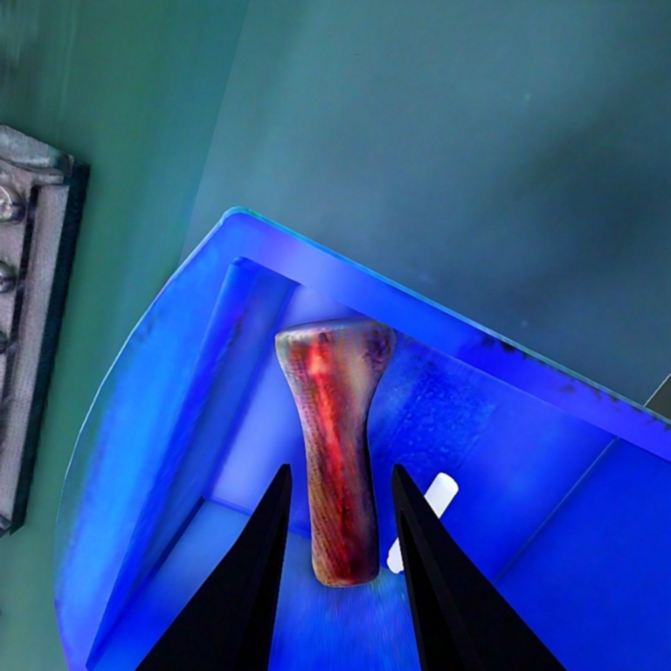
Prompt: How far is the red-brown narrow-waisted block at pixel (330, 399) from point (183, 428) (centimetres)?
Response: 5cm

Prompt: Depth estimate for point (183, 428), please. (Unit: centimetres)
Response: 6cm

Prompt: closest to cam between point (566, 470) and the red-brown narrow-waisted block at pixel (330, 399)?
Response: The red-brown narrow-waisted block at pixel (330, 399)

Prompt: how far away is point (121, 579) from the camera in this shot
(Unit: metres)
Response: 0.07m

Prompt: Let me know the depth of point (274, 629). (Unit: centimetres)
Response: 10cm

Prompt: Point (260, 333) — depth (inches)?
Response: 4in

